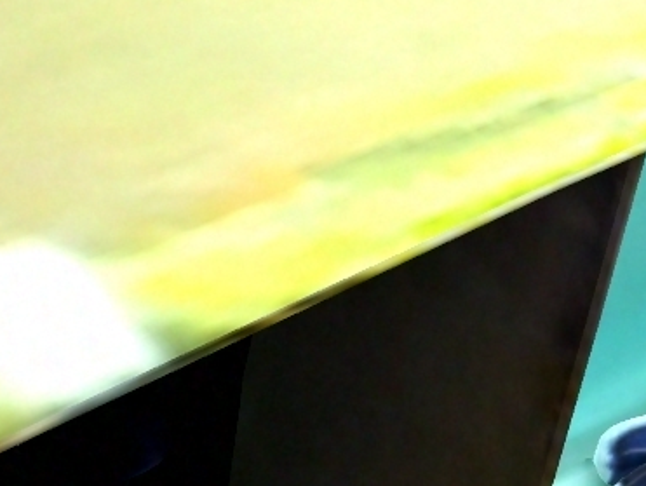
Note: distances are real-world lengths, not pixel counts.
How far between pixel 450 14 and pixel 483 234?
0.317 ft

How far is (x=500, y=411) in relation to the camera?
665 millimetres

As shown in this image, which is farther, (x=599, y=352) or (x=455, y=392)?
(x=599, y=352)

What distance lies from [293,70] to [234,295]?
82mm

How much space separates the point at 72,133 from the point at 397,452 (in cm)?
23.8

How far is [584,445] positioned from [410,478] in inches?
14.19

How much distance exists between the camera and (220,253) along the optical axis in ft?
1.648

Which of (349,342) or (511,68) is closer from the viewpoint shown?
(511,68)

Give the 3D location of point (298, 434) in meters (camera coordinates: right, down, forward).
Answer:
(-0.008, 0.064, 0.819)

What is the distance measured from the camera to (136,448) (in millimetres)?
885

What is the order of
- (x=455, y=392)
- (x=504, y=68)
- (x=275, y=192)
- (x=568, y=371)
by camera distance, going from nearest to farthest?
(x=275, y=192), (x=504, y=68), (x=568, y=371), (x=455, y=392)

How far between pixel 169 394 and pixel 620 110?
38.3 centimetres

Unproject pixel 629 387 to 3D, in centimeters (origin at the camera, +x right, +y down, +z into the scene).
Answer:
(13.9, 6.6, 111.3)

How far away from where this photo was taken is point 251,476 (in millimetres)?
873

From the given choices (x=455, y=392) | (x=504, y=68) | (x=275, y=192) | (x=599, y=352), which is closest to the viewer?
(x=275, y=192)

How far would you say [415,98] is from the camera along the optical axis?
0.554 metres

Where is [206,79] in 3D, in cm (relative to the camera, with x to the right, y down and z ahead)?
(-2.6, -3.7, 55.0)

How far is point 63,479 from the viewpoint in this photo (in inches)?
34.43

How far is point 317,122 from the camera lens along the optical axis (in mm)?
542

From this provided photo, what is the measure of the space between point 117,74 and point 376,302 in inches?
8.39

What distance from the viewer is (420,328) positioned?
714 millimetres

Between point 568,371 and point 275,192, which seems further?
point 568,371

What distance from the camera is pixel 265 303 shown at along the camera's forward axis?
0.491 meters
